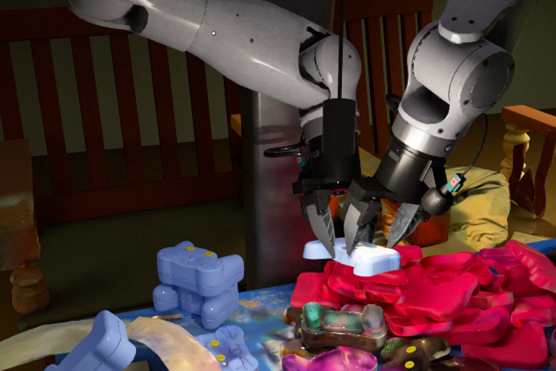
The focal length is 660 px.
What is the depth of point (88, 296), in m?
1.491
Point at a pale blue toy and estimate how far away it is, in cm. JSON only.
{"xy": [383, 260], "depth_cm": 80.9}
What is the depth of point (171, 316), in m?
1.034
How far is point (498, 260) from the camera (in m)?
1.087
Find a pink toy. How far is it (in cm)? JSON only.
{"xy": [444, 298], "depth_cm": 92.6}
